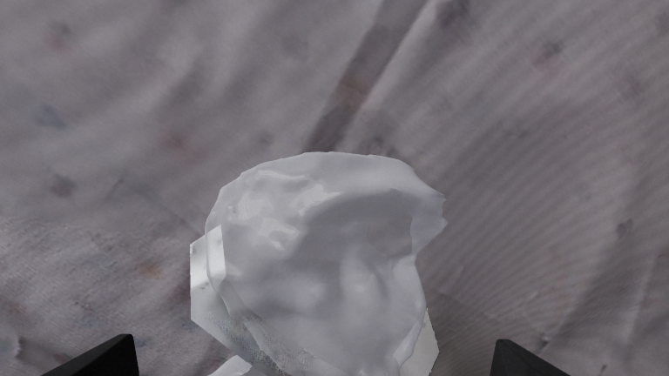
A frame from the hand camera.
What's the distance to the crumpled translucent wrapper at (337, 239) from the camera position (inches)? Just the number. 4.8
Identify the one closer to the camera: the spot at pixel (228, 330) or the spot at pixel (103, 374). spot at pixel (103, 374)
At what distance from the camera does the spot at pixel (101, 353) appear (inches)? Just the number. 3.7
If I'm looking through this camera, how far away is the spot at pixel (92, 364) (inches)? Just the number. 3.5
Need depth of the spot at pixel (247, 342) from the camera. [inches] Just the number. 4.8
Checking: how far is the spot at pixel (219, 314) from my camera right now (inches)? Just the number. 4.7
